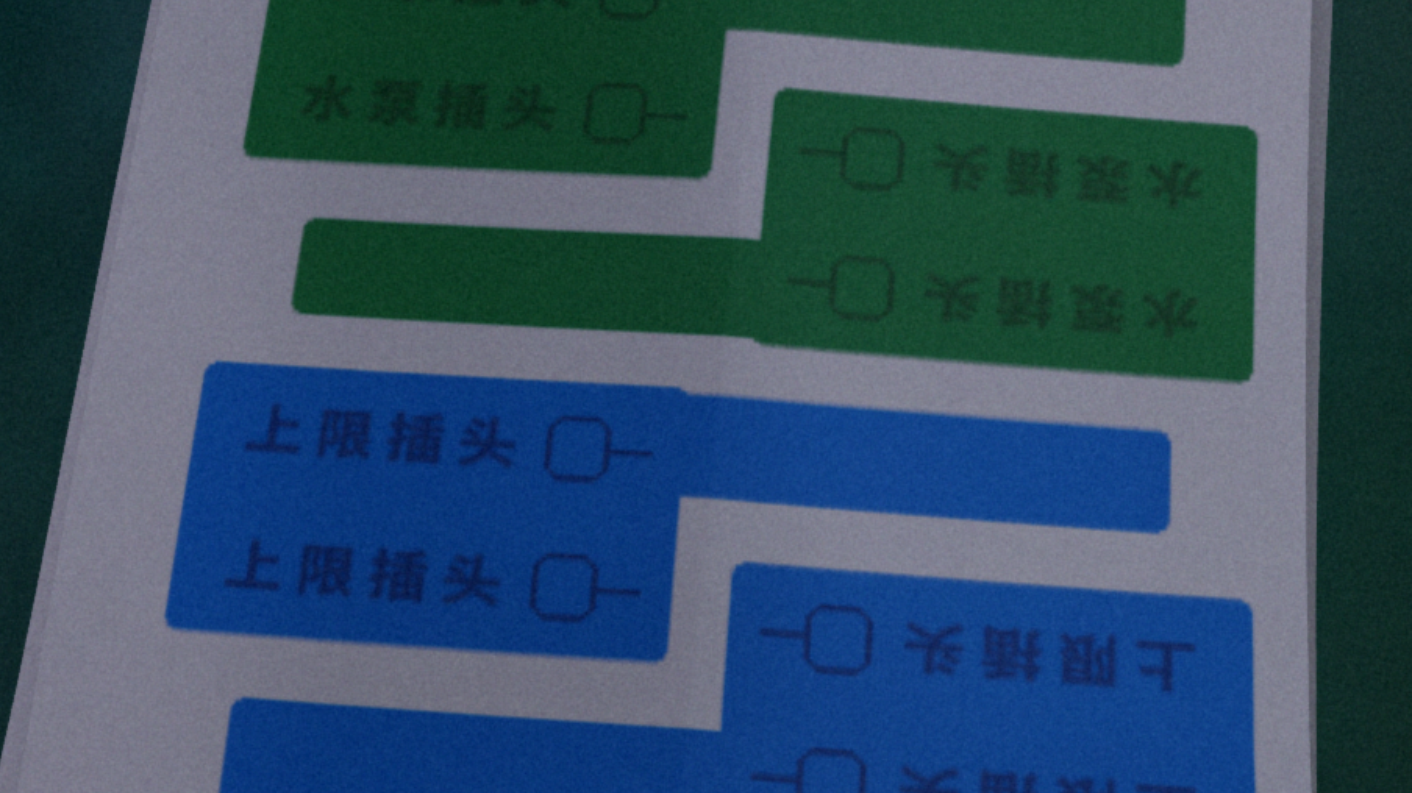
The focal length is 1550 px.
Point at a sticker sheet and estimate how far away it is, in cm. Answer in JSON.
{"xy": [555, 362], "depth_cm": 10.3}
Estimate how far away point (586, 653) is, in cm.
9.8
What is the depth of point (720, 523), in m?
0.10
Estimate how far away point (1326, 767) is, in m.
0.24
